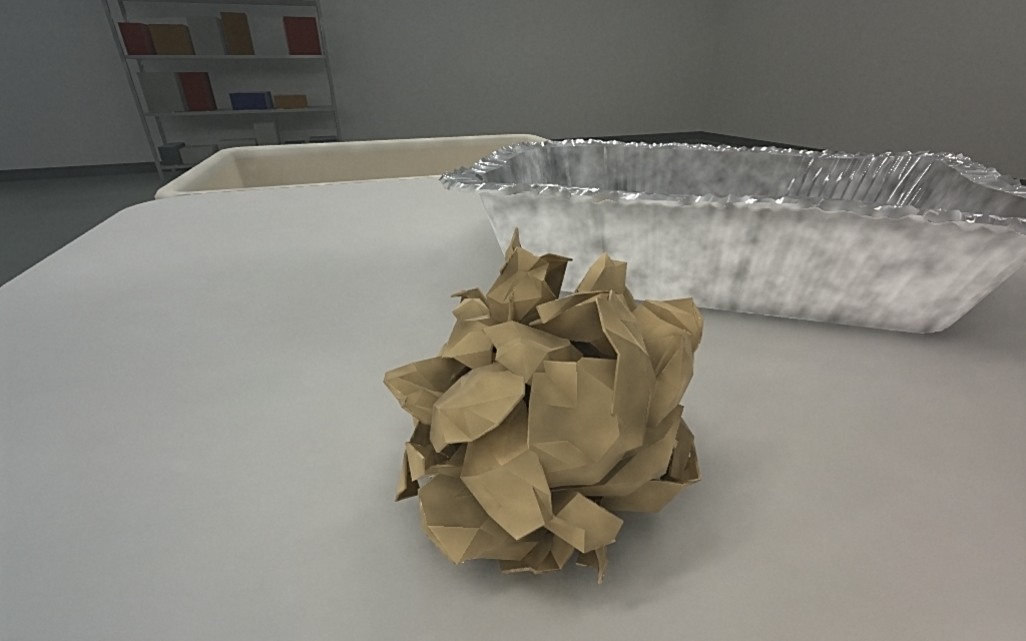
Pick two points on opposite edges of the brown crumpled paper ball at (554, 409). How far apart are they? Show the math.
Real span ≈ 6.5 cm
Opposite edges: (430, 540), (659, 301)
Apparent span = sqrt((659 - 430)^2 + (540 - 301)^2) = 331 px
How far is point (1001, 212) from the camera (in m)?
0.178
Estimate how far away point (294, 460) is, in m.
0.124
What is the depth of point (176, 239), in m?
0.292
